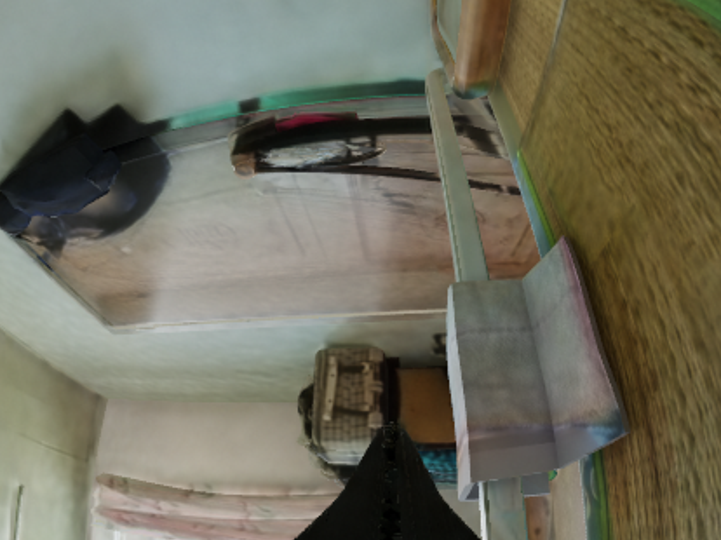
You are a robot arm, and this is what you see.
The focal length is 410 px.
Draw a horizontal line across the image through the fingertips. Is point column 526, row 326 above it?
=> yes
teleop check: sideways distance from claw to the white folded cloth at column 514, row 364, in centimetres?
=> right: 8.4 cm
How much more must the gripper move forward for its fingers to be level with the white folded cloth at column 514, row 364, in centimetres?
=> approximately 16.6 cm
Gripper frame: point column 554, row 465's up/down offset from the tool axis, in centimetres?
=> down: 12.3 cm
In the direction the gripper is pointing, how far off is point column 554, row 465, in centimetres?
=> approximately 9.8 cm
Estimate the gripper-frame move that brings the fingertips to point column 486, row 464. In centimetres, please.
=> right: 5.8 cm; down: 12.6 cm; forward: 10.5 cm
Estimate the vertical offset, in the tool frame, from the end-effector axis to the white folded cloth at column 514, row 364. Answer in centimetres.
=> down: 8.8 cm
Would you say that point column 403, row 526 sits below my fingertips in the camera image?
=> yes
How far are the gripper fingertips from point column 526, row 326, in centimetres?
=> approximately 22.7 cm
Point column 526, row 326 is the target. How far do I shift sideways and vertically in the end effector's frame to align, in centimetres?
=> right: 9.8 cm; down: 7.1 cm
